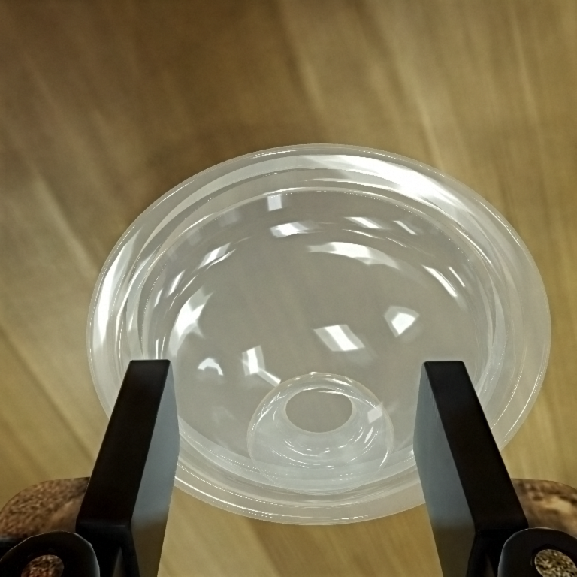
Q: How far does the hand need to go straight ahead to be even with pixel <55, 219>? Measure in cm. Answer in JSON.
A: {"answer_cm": 2.4}
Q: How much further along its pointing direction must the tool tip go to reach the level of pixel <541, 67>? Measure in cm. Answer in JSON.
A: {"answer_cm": 2.3}
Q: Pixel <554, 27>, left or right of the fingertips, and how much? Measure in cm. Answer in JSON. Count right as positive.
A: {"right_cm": 4.4}
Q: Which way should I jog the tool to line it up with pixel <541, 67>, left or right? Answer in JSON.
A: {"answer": "right"}
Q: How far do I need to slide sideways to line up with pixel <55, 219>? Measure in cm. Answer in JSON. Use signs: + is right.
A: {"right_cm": -4.8}
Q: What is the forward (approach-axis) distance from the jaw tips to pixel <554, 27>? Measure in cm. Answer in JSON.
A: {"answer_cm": 2.3}
